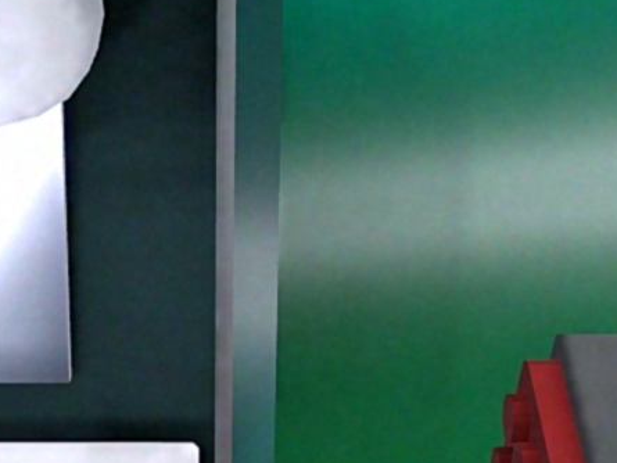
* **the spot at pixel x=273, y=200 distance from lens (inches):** 2.8
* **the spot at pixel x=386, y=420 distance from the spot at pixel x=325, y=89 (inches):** 1.4
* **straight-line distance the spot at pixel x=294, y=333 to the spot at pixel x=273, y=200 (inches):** 3.2
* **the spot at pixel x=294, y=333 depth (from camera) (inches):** 6.0
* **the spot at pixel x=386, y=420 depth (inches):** 6.2
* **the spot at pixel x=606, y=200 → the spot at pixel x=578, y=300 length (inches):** 0.4
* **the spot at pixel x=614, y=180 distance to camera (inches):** 6.0
